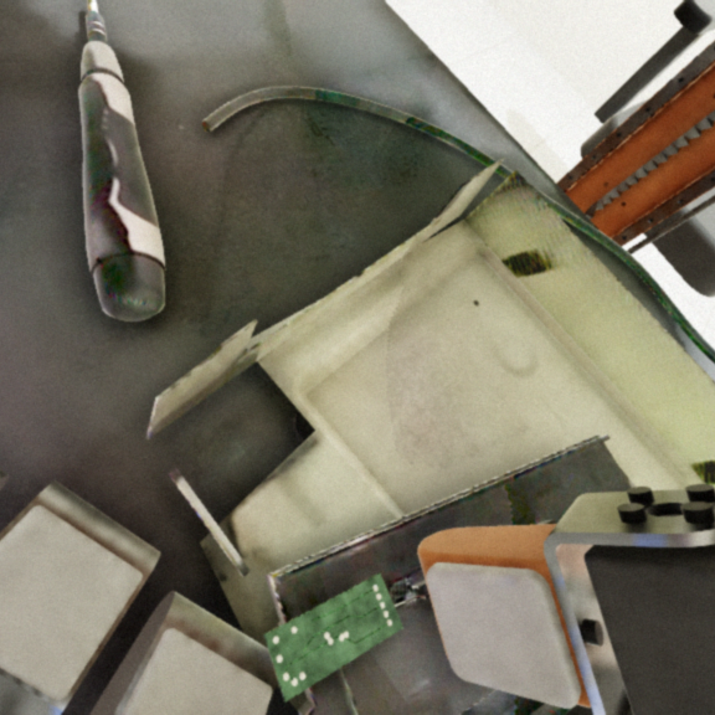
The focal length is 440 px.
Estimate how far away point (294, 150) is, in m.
0.20
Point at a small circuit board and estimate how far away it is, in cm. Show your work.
Pixel: (368, 607)
Edges: (273, 669), (393, 605)
Apparent span = √((393 - 273)² + (669 - 605)²) = 136 px
Real span ≈ 3.2 cm
Distance = focal length · real span / apparent span = 440 · 3.2 / 136 = 10.4 cm
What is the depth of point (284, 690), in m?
0.09
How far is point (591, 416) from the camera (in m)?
0.19
